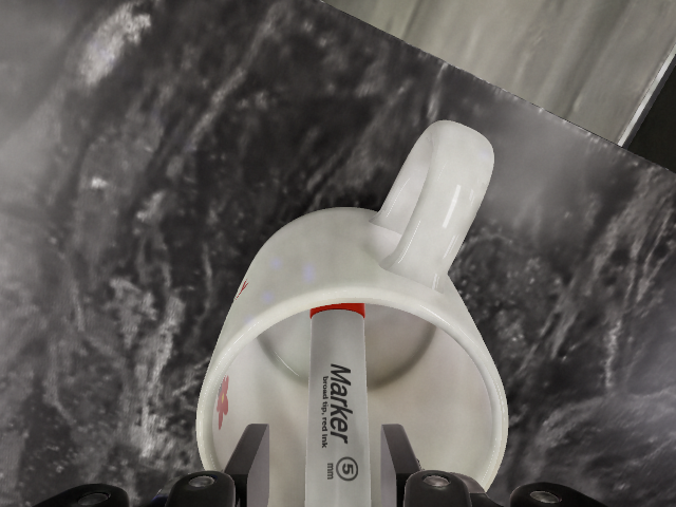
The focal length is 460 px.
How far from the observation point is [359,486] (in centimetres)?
14.0

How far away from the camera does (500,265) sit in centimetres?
22.6

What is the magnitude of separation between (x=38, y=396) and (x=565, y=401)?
0.280 m

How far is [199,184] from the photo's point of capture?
216 millimetres

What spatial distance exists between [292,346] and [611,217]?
167mm

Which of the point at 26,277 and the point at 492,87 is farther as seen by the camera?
the point at 26,277

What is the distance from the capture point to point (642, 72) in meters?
1.117

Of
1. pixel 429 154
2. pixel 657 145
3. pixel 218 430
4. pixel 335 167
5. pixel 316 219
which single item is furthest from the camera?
pixel 657 145

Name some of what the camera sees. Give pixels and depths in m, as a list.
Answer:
- red capped marker pen (341,343): 0.168 m

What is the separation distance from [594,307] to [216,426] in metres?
0.193

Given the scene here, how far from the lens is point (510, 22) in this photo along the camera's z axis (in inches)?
42.82

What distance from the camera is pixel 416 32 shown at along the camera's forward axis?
3.582 ft

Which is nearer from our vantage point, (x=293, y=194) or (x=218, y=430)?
(x=218, y=430)

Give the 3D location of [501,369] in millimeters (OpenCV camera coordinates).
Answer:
(85, 61, 241)

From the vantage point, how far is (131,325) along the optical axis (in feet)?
0.765

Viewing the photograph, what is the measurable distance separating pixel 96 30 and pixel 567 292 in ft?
0.820

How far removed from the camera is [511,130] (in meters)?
0.210

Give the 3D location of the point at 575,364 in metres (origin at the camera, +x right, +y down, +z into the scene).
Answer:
(0.124, 0.058, 0.240)
